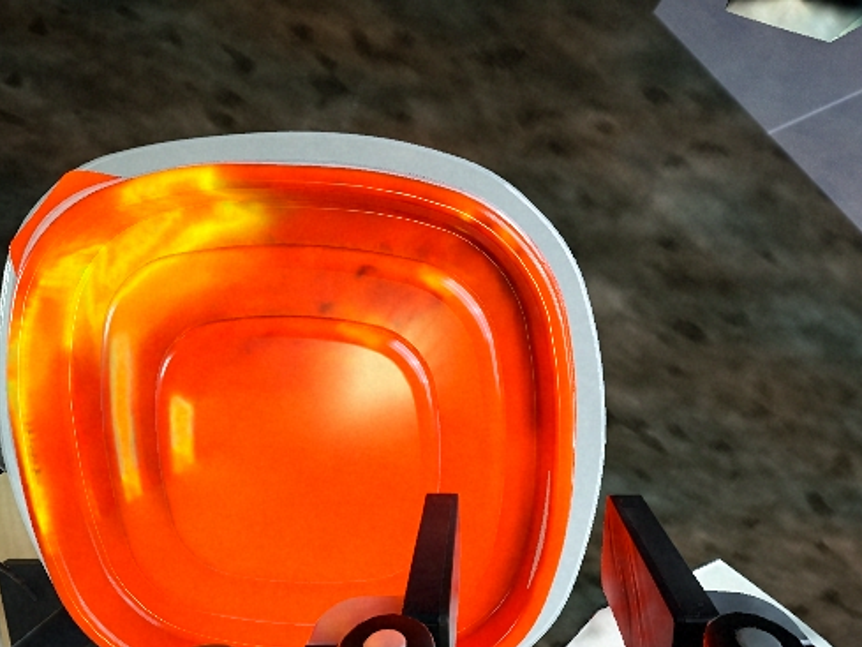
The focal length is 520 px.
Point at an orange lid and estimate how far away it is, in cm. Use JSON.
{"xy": [238, 328], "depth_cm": 13.7}
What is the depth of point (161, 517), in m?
0.153
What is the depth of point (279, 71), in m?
0.213
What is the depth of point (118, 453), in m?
0.149
